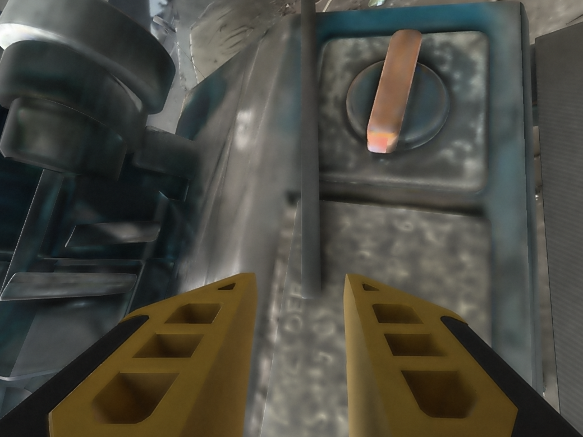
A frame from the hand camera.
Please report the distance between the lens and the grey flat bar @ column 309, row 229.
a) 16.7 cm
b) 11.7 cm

b

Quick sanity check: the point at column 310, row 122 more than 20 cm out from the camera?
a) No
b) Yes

a

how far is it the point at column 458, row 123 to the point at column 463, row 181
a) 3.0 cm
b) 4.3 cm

a

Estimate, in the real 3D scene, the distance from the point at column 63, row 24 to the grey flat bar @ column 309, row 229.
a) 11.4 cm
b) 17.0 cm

b

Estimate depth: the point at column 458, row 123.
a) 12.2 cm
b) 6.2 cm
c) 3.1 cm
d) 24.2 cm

a

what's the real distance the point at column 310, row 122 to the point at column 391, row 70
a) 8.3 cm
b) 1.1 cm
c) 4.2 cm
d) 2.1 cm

c

